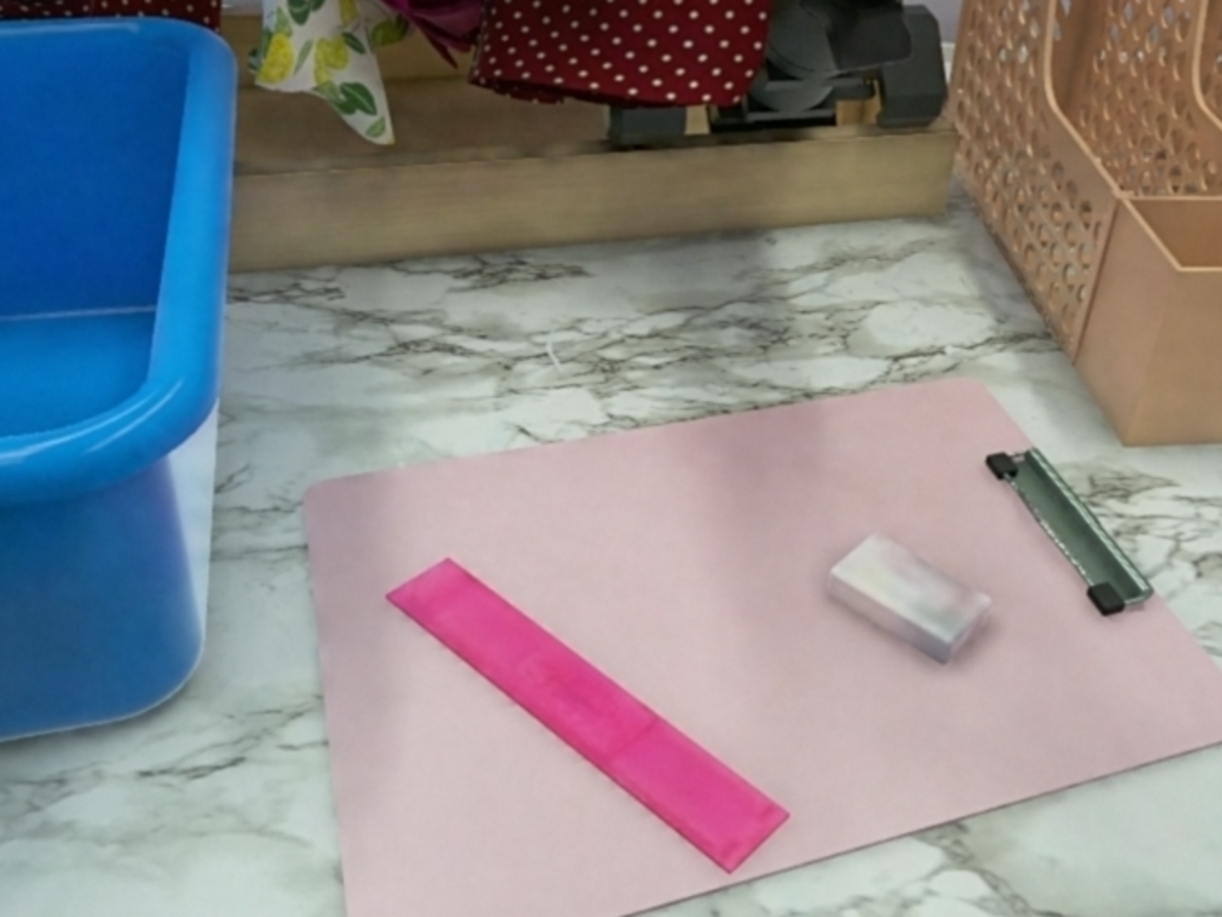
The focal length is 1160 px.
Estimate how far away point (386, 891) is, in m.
0.337
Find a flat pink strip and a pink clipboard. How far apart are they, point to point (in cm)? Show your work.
Flat pink strip: at (710, 796), depth ≈ 36.6 cm
Pink clipboard: at (1096, 657), depth ≈ 42.6 cm
Offset across the image ≈ 14.3 cm
Depth offset = 42.6 - 36.6 = 6.0 cm
Straight-line distance = √(offset across the image² + depth offset²) = √(14.3² + 6.0²) = 15.5 cm
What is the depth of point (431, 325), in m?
0.562
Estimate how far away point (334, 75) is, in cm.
51.2
